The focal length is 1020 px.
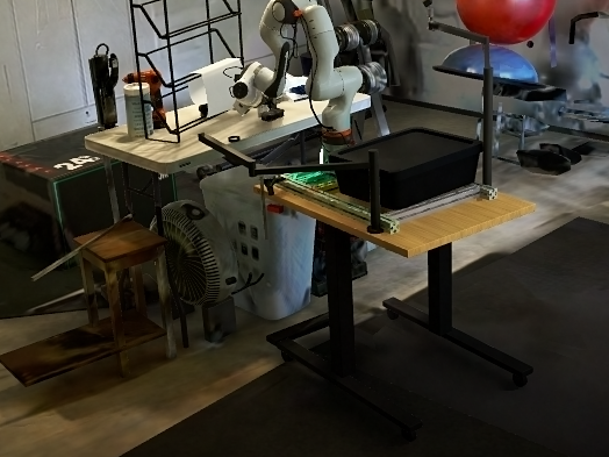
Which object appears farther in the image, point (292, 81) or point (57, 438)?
point (292, 81)

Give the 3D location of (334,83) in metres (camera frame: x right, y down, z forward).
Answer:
(0.112, -0.550, 3.851)

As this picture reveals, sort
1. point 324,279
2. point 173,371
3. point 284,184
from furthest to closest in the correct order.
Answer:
point 324,279 > point 173,371 > point 284,184

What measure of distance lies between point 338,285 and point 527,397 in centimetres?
85.1

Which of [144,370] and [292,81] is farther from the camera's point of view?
[292,81]

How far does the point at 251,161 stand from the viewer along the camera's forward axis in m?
3.38

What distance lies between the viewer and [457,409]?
3821 mm

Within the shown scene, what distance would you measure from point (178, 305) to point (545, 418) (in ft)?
5.19

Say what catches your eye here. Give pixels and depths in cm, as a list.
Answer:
- black wire rack [239,22]: 448.0 cm
- brown wooden furniture [123,334]: 411.3 cm
- wipes canister [136,116]: 429.8 cm
- dark upright cylinder [105,119]: 450.3 cm

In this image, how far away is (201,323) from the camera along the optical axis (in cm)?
458.4

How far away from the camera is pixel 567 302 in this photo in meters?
4.58

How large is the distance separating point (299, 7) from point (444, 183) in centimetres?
88.3

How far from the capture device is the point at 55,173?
16.673 ft

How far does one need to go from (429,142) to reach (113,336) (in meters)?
1.52

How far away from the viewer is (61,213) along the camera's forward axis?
5.08 m

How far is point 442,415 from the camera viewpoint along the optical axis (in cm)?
377.6

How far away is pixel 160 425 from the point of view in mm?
3835

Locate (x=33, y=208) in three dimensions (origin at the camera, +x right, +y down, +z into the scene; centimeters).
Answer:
(-138.8, -10.1, 522.1)
